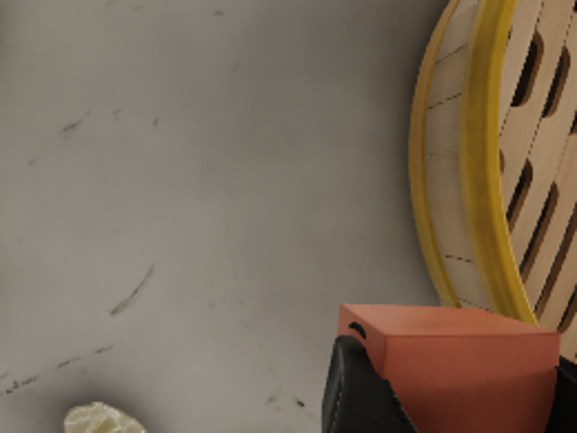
What's the range from the camera to pixel (156, 278)? [centimeters] A rough figure will do. Just the number.
Answer: 22
Depth reading at pixel (76, 383)? [centimeters] A rough figure will do. Just the number.
Answer: 22
Along the viewing direction, how far away is pixel (76, 276)? [centimeters] A rough figure will do. Just the number.
Answer: 22
Could you estimate how far pixel (271, 145) is from the camera? [centimeters] A rough figure will do. Just the number.
Answer: 22
what depth is pixel (245, 69) at
[centimeters] A rough figure will do. Just the number.
Answer: 22
If you stretched a string from pixel (76, 276) straight to pixel (245, 69), how long would it be? [centimeters] A rough figure will do. Just the number.
Answer: 10
Guess how far pixel (369, 123) is from the lens. [centimeters] A rough figure will do. Just the number.
Answer: 23
Given 9 centimetres, is pixel (58, 247) nearer the camera than that? (yes/no)
Answer: no
